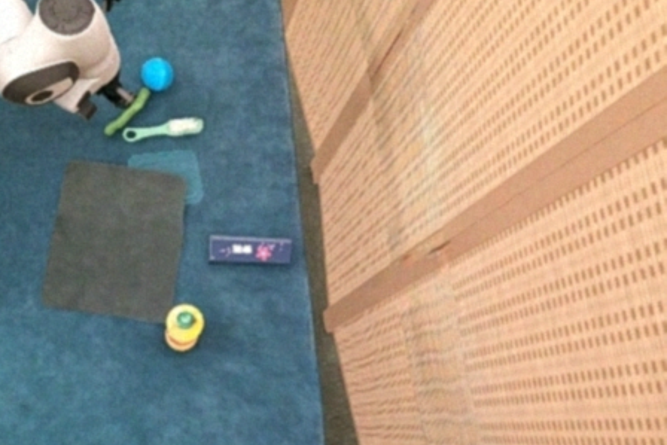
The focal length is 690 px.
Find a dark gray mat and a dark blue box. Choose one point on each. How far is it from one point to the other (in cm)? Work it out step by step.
Dark gray mat: at (100, 240), depth ≈ 133.9 cm
Dark blue box: at (237, 249), depth ≈ 134.9 cm
Difference in the image plane ≈ 26.4 cm
Depth difference = 134.9 − 133.9 = 1.0 cm
Distance = √(difference in the image plane² + depth difference²) = √(26.4² + 1.0²) = 26.4 cm
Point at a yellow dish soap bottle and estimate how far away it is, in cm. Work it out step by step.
Position in the image: (180, 337)
Edges: (166, 327), (202, 327)
Size in pixels = 202 − 166 = 36 px
True size ≈ 5.8 cm
Distance from the camera = focal length × true size ÷ size in pixels = 690 × 5.8 ÷ 36 = 111.2 cm
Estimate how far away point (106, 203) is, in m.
1.353
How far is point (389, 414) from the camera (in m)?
1.703
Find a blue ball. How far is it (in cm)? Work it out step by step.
Position in the image: (155, 67)
Edges: (157, 58), (157, 90)
Size in pixels = 90 − 58 = 32 px
True size ≈ 6.2 cm
Distance from the camera = focal length × true size ÷ size in pixels = 690 × 6.2 ÷ 32 = 133.7 cm
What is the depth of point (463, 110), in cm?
117.4
